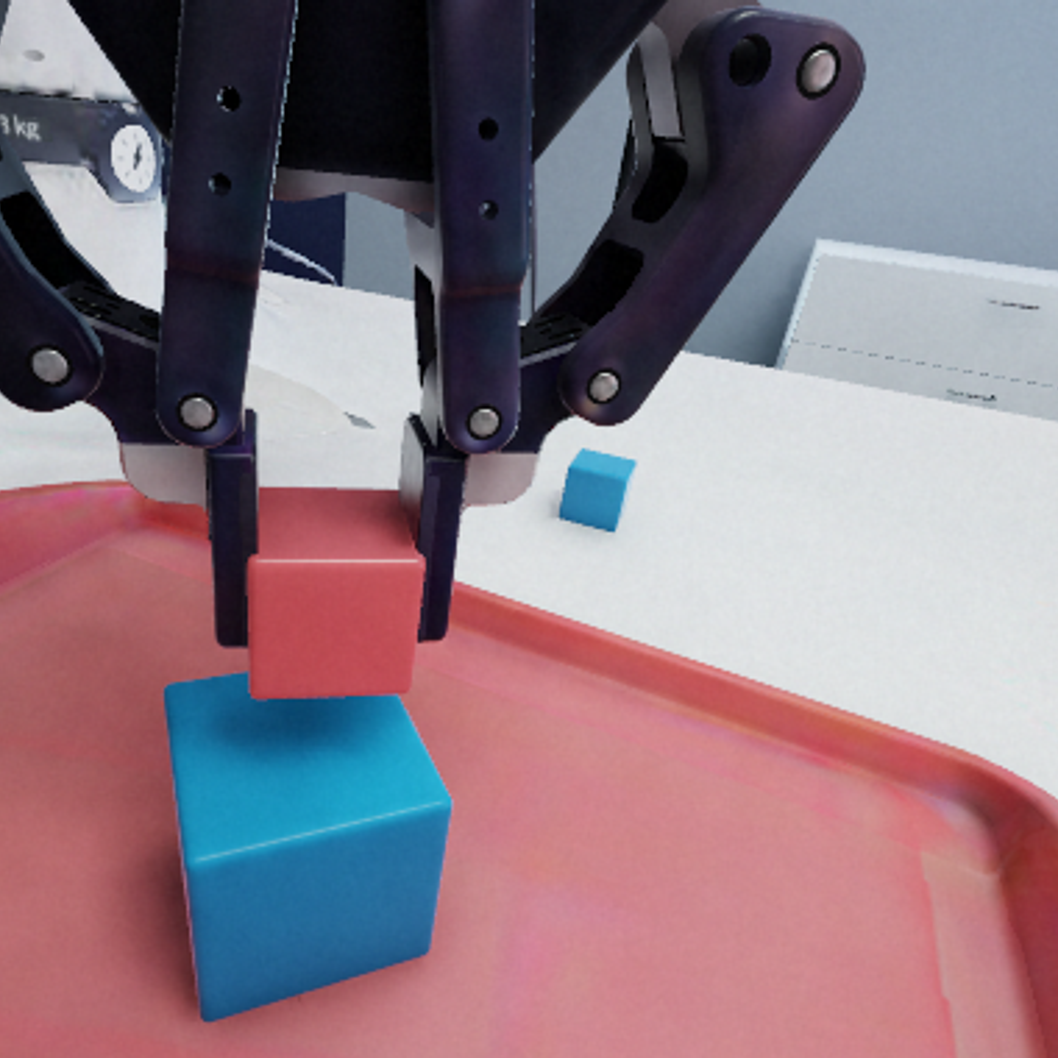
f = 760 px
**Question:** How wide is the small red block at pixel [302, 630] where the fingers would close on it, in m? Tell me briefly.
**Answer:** 0.029m or so.

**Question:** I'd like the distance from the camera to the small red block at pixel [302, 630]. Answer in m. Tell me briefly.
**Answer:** 0.128m, roughly.

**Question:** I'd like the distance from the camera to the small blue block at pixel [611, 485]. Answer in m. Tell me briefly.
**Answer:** Close to 0.359m.

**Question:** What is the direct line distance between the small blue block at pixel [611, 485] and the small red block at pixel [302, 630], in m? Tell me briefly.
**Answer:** Best guess: 0.258m.

